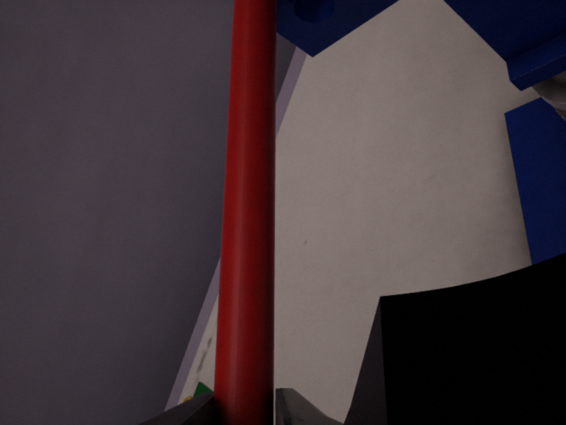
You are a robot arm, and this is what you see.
Find the distance between the surface at 156,90 and the camera. (in centimetres) Format: JSON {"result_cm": 46.1}
Depth to the surface at 40,330, please. (in centimetres) Format: JSON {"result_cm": 43.5}
Distance from camera: which is greater, the surface at 366,124 or the red rod at 251,381? Format: JSON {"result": "surface at 366,124"}
Please identify which of the surface at 428,85 and the surface at 530,144 is nearest the camera. Format: JSON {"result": "surface at 530,144"}
I need to know: is the surface at 219,38 over 40cm from the camera? Format: JSON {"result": true}
The surface at 175,173 — depth (centimetres)? Format: JSON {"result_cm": 48.3}
Please give distance of the surface at 175,173 from the red rod at 251,381. (in centimetres) Format: JSON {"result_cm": 38.6}
